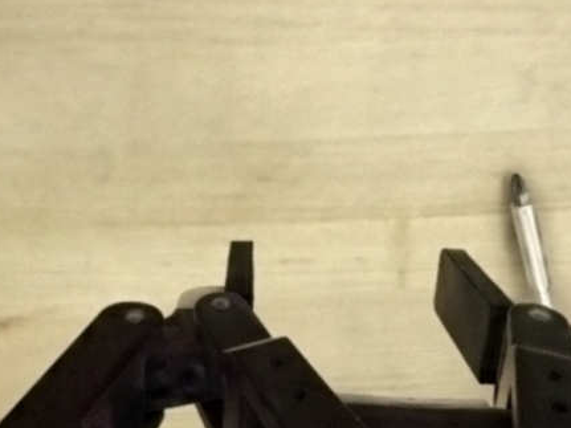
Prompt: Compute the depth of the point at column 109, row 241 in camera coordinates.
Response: around 9.4 inches

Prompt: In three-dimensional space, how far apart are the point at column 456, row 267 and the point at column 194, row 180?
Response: around 4.7 inches

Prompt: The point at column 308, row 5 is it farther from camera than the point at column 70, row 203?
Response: no

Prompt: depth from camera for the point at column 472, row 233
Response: around 10.3 inches

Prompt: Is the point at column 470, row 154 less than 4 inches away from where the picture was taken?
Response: no

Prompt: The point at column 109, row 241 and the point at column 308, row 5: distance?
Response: around 5.4 inches

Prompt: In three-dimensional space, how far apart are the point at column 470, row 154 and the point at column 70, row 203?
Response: around 7.1 inches

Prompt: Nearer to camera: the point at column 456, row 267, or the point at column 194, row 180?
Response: the point at column 456, row 267

